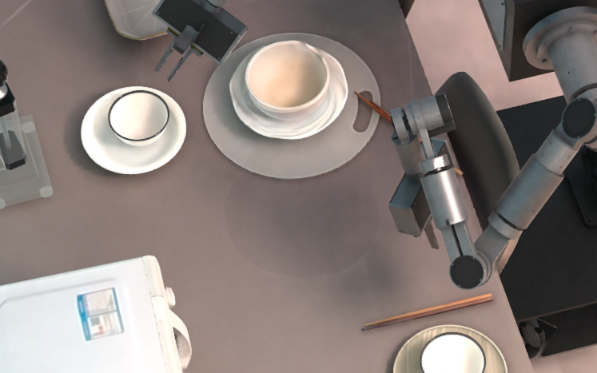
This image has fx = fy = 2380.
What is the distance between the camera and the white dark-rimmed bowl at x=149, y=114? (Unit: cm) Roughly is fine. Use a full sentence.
Relative to the camera, the white dark-rimmed bowl at x=149, y=114 sits at a depth of 452 centimeters.
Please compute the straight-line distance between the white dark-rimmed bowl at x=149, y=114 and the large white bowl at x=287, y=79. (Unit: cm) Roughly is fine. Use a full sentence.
A straight line from the white dark-rimmed bowl at x=149, y=114 to the large white bowl at x=287, y=79 would be 27 centimeters long.
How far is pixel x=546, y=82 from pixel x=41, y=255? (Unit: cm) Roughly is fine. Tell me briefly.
Straight-line distance, pixel x=546, y=82 to pixel x=41, y=255: 156 centimeters.
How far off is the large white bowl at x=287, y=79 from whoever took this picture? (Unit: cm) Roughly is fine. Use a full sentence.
The camera sees the large white bowl at x=287, y=79 at a depth of 455 centimeters.
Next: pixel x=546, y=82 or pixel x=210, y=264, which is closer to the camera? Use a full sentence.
Of pixel x=546, y=82 and pixel x=210, y=264, the camera is closer to pixel x=210, y=264.
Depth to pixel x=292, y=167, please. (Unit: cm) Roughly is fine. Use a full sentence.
From where the picture was taken, pixel x=292, y=167 is about 447 centimeters away.
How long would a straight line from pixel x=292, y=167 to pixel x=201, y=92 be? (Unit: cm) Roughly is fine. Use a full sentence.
Pixel x=292, y=167 and pixel x=201, y=92 sit about 25 centimeters from each other.
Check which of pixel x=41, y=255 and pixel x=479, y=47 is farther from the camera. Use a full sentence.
Between pixel x=41, y=255 and pixel x=479, y=47, the more distant from the lens is pixel x=479, y=47.
